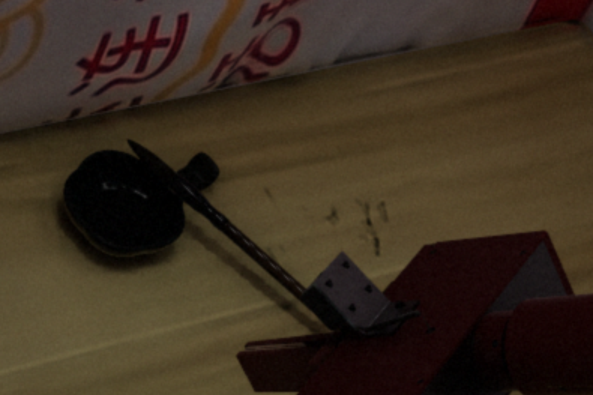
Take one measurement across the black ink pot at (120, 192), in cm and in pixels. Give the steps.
Real size ≈ 6.9 cm
Edges: (79, 164), (163, 248)
Apparent size = √((163 − 79)² + (248 − 164)²) = 119 px
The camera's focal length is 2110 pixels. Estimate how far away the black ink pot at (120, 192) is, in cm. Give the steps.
Distance from the camera = focal length × real size ÷ apparent size = 2110 × 6.9 ÷ 119 = 122.3 cm
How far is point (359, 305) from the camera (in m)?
1.006
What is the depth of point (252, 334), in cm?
118.4
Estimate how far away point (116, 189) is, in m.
1.202
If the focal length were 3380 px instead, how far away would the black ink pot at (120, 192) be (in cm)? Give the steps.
Distance from the camera = focal length × real size ÷ apparent size = 3380 × 6.9 ÷ 119 = 196.0 cm
